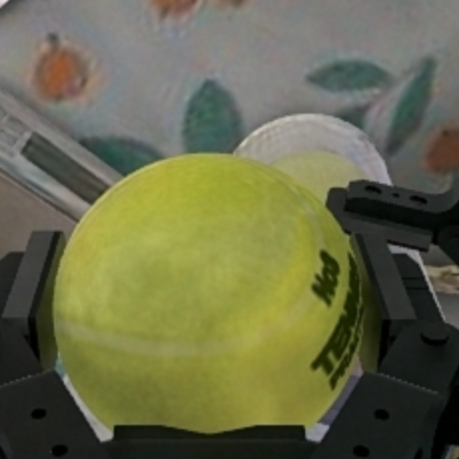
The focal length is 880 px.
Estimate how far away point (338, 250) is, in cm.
17.6
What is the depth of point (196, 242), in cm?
16.3
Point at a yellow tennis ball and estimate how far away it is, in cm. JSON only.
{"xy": [234, 320], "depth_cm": 15.9}
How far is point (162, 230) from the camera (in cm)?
16.5
